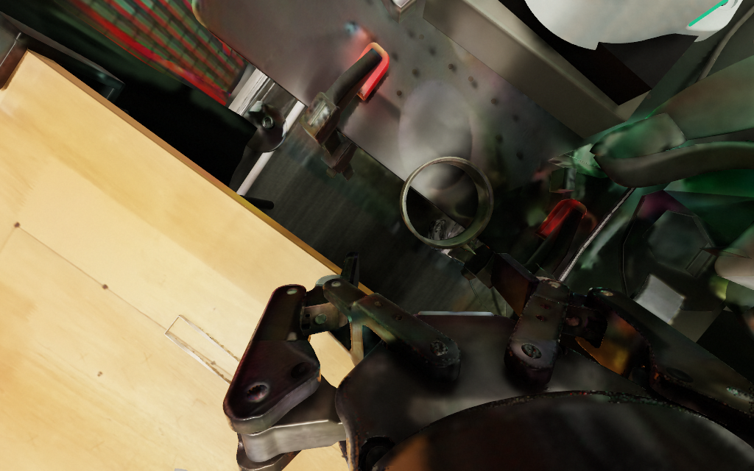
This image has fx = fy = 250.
How far is the tape roll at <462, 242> beyond where the jaws currently end, along the gripper axis? Roughly is fine. 6 cm
To line the hand up with the spot at <529, 178>, how far left or right, and how far up or down? Roughly is fine. 12 cm to the right, 4 cm up
How far do I shift left or right to line up with the tape roll? Roughly is fine. 5 cm to the right
For the next grasp on the spot at <6, 261>, shift left or shift right? Left
On which side, left or right, of the fingers is the spot at <698, 176>? Right
I'd like the distance from the camera to the spot at <6, 261>. Roughly is fine. 24 cm
In the eye-in-hand camera, how far vertically is the spot at <6, 261> from the gripper's approach line? Roughly is fine. 3 cm down
